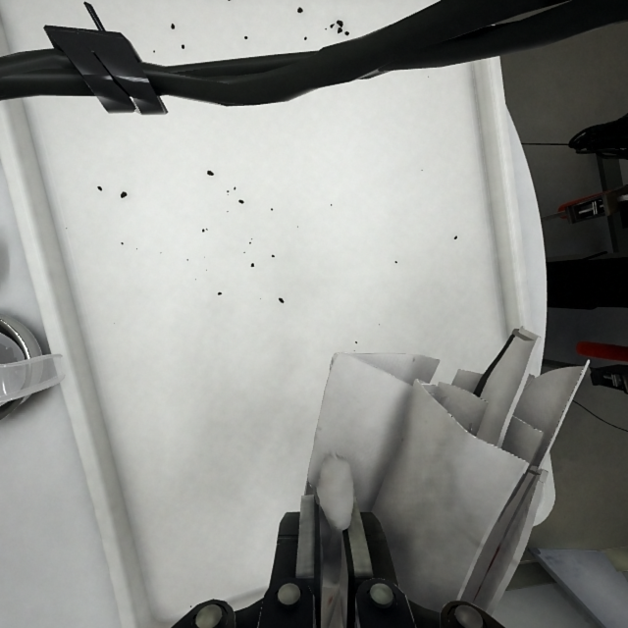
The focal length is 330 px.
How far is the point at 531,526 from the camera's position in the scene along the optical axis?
9.8 centimetres

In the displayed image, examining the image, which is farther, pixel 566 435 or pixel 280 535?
pixel 566 435

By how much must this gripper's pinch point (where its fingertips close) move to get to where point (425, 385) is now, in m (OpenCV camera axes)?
(0.042, -0.048, 0.015)

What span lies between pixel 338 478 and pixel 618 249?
156.3 centimetres

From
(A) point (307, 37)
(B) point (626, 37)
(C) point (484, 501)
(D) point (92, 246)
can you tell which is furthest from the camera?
(B) point (626, 37)

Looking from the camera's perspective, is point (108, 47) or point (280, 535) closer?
point (108, 47)

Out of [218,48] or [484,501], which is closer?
[484,501]

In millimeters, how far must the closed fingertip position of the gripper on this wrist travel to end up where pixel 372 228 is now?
273

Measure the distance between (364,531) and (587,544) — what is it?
6.050ft

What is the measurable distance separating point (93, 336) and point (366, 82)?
0.35m

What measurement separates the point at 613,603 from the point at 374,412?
65.12 inches

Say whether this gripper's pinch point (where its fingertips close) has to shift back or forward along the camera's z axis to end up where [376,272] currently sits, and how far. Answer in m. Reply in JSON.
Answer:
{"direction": "forward", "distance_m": 0.215}

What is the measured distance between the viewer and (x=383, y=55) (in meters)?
0.06

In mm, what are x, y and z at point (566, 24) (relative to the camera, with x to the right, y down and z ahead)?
(39, -45, 51)

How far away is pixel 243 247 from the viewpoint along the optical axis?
313 mm

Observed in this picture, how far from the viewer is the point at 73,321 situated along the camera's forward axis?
0.922 ft

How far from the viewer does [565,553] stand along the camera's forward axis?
50.77 inches

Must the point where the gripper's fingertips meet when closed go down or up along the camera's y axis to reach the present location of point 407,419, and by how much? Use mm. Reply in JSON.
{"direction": "up", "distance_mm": 36}

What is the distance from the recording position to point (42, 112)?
27.6 centimetres

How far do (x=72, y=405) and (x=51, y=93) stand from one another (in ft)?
0.91

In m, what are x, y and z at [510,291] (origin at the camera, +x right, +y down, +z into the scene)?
(0.209, -0.023, 0.351)

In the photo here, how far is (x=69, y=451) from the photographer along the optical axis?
30.2 centimetres

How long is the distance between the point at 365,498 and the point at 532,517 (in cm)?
5.5

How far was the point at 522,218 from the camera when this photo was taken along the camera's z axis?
1.217 ft

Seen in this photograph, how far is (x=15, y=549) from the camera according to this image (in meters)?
0.30

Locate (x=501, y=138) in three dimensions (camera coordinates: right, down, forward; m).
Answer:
(0.186, -0.173, 0.327)

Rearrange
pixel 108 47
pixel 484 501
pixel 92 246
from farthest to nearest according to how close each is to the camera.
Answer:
pixel 92 246 > pixel 484 501 > pixel 108 47
